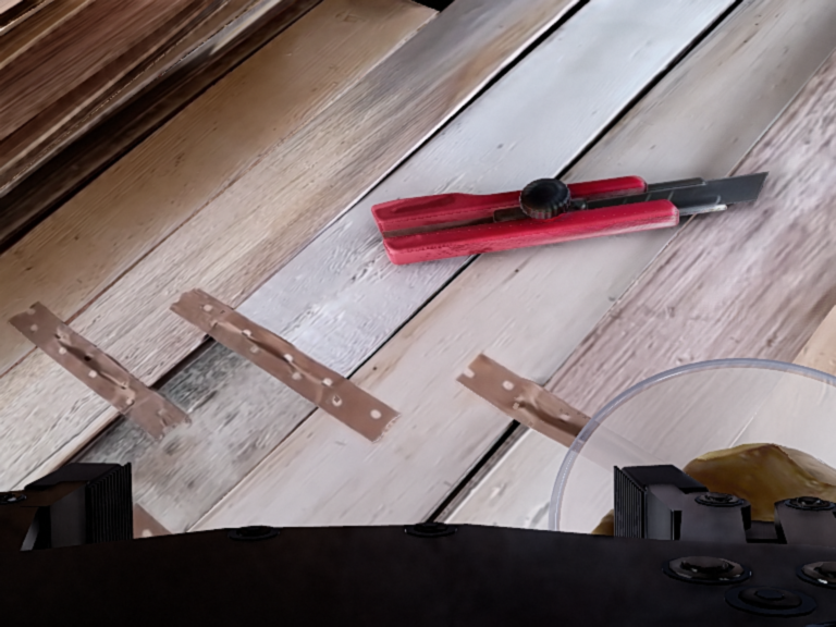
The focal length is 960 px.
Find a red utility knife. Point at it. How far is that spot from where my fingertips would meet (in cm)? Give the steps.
Where the fingertips would meet: at (374, 513), depth ≈ 14.6 cm
Red utility knife: at (441, 228), depth ≈ 46.4 cm
Ahead = object depth - fingertip depth = 46.4 - 14.6 = 31.8 cm
Right of the fingertips ≈ 1.8 cm
Down from the fingertips ≈ -7.2 cm
Distance = √(ahead² + right² + down²) = √(31.8² + 1.8² + (-7.2)²) = 32.7 cm
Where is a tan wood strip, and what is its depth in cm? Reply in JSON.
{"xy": [196, 166], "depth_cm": 54.2}
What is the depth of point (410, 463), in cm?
38.5
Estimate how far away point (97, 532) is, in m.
0.13
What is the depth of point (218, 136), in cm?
55.5
